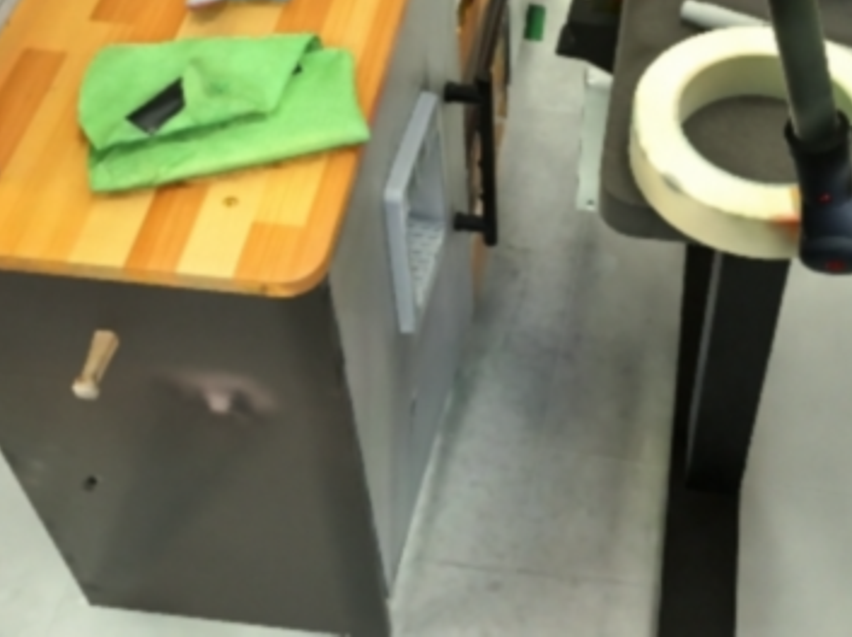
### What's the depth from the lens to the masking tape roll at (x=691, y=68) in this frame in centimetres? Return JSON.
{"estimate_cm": 56.3}

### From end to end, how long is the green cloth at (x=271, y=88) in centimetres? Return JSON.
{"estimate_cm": 16.0}

